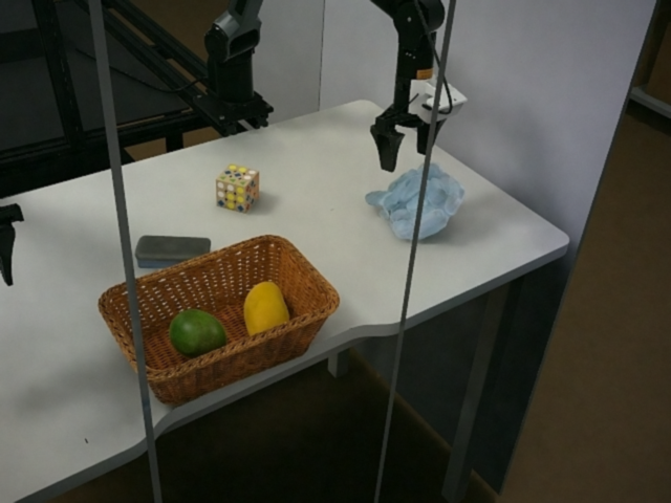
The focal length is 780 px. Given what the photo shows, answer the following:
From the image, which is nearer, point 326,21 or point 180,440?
point 326,21

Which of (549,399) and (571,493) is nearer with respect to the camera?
(571,493)

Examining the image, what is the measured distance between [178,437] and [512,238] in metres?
0.994

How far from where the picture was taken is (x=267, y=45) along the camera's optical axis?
2.007 m

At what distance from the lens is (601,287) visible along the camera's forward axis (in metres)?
2.437

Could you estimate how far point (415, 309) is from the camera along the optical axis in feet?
3.869

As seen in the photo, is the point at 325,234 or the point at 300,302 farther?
the point at 325,234

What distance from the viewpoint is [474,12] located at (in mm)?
1373

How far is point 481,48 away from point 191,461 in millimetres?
1135

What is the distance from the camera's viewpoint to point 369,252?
4.213 feet

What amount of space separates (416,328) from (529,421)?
1.372 feet

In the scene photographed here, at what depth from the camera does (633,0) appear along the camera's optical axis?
1.115m

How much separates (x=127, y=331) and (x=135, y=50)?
0.965 meters

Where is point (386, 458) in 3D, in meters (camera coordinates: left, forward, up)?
(-0.122, 1.876, -0.497)

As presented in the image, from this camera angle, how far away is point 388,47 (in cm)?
160.3

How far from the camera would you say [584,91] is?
1236 millimetres

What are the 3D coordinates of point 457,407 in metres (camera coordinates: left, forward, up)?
(-0.285, 1.820, -0.363)
